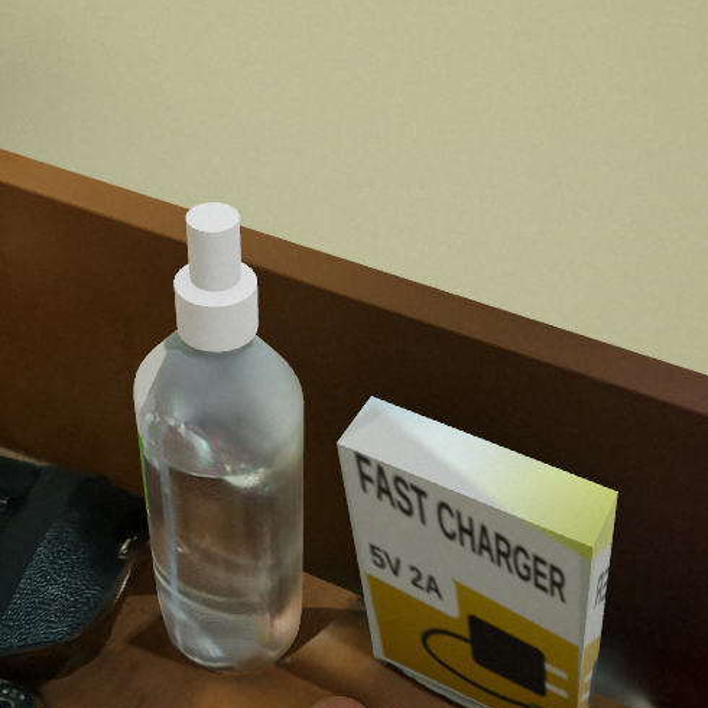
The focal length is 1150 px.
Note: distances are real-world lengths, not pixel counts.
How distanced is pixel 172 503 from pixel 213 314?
75 mm

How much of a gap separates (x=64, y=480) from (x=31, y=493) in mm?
16

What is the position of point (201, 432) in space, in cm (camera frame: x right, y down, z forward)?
(-4.9, 2.5, 36.7)

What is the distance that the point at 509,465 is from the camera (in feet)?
1.158

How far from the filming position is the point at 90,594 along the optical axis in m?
0.440

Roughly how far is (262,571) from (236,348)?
0.090m

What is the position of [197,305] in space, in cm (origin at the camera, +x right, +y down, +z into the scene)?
(-4.8, -1.5, 35.3)

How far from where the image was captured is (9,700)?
42.7cm

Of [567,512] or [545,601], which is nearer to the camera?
[567,512]

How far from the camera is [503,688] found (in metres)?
0.421

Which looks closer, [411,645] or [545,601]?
[545,601]

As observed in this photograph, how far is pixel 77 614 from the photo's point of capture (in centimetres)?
43.3

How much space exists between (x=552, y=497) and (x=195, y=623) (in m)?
0.156

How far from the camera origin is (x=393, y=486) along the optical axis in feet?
1.178

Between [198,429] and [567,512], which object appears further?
[198,429]

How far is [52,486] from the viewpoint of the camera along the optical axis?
1.665 ft

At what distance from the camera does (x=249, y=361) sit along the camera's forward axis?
0.371 meters
